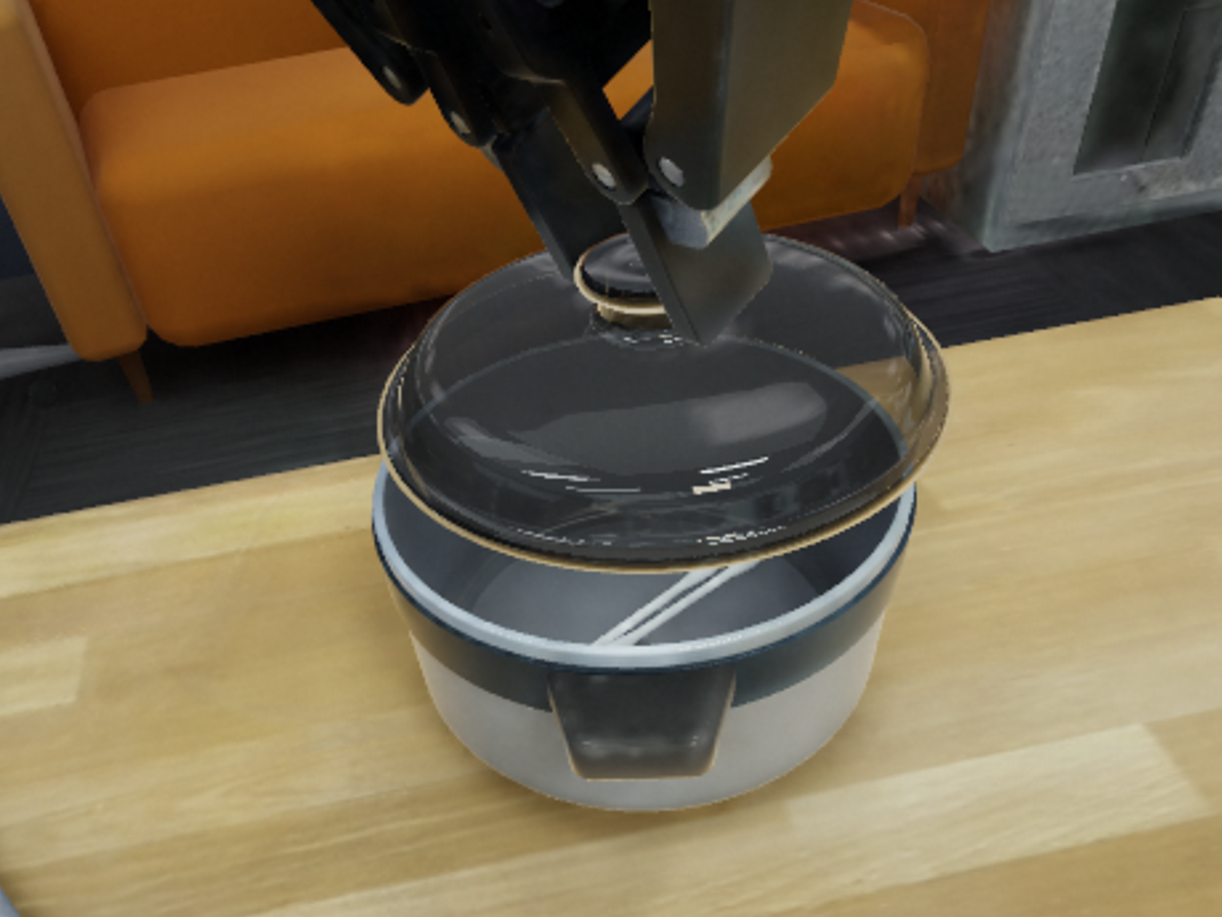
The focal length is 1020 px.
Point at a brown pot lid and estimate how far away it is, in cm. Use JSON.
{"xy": [790, 458], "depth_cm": 18.3}
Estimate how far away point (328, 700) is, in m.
0.276
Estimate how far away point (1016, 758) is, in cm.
24.0
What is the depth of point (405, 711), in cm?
27.0
